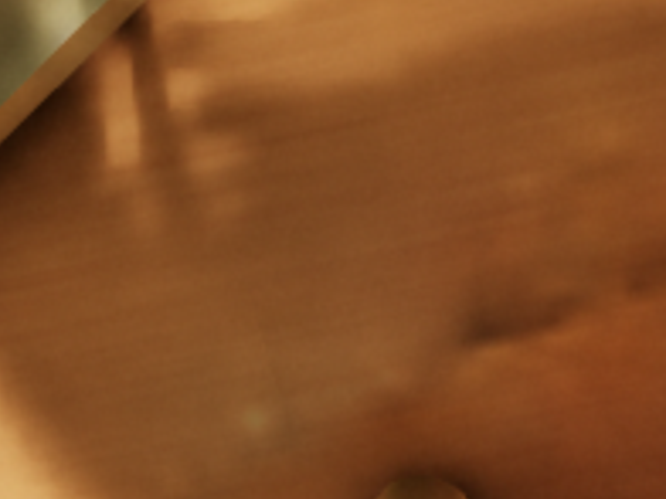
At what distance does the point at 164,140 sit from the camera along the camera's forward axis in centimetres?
18.1

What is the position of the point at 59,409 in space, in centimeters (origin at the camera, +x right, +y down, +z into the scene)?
(-6.3, 3.7, 19.0)

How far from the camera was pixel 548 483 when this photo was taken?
0.181 m

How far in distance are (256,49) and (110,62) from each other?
3.2 centimetres

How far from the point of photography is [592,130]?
17.2cm

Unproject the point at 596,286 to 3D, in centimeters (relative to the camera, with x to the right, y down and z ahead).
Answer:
(6.0, 0.9, 17.6)

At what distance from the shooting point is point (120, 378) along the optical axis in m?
0.188

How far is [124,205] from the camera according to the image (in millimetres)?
184

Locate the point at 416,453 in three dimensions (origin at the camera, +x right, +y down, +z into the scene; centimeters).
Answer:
(2.0, 4.8, 18.3)

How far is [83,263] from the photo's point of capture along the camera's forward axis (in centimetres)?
18.6

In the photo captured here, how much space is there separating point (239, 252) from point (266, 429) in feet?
0.136

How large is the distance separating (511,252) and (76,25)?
101 mm

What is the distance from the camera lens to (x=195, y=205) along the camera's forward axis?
182 millimetres

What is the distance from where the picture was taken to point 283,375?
0.184 m

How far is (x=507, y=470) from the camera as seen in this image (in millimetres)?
182
